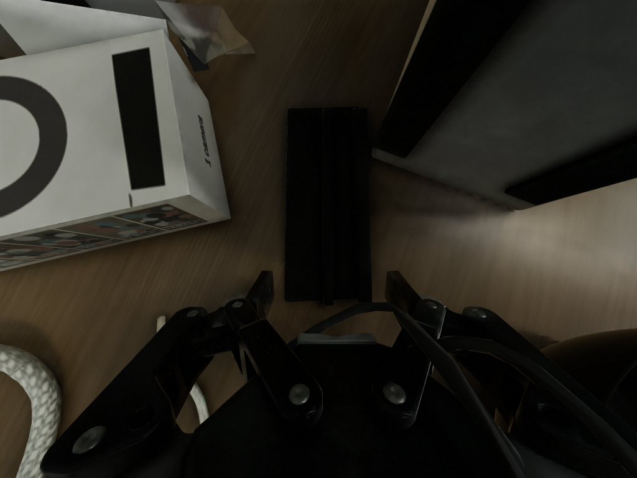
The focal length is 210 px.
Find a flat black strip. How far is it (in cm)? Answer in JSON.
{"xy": [326, 272], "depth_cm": 15.9}
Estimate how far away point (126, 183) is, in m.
0.118
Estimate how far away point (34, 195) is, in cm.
11.7
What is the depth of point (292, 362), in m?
0.066
